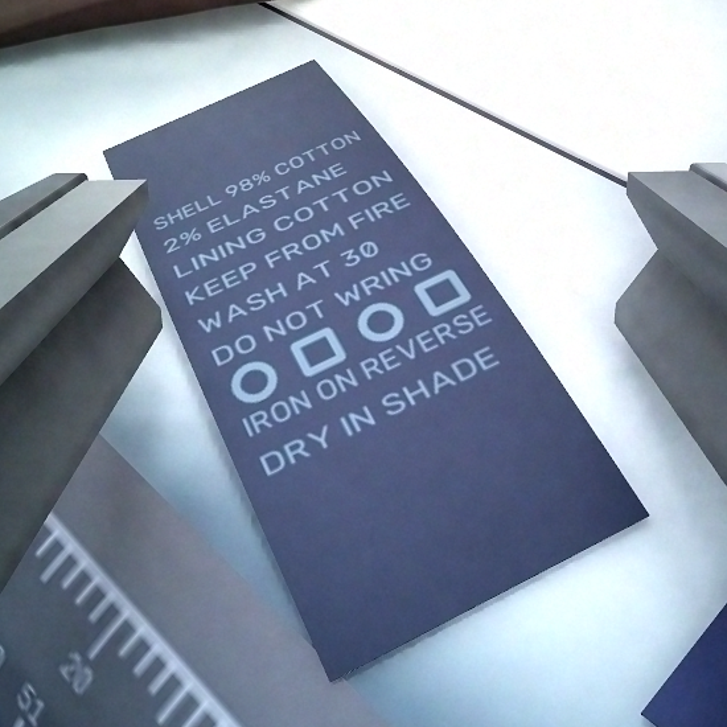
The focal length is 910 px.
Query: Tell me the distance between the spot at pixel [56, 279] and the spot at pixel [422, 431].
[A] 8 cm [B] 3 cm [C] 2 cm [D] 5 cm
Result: D
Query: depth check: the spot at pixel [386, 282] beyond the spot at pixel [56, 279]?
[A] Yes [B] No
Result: A
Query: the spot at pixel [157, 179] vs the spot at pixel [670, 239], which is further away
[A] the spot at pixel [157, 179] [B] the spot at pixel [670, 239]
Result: A
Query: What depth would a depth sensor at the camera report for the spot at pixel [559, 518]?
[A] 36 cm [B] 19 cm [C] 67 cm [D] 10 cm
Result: D
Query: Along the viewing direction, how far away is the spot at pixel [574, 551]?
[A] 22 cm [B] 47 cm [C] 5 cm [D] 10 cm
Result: D
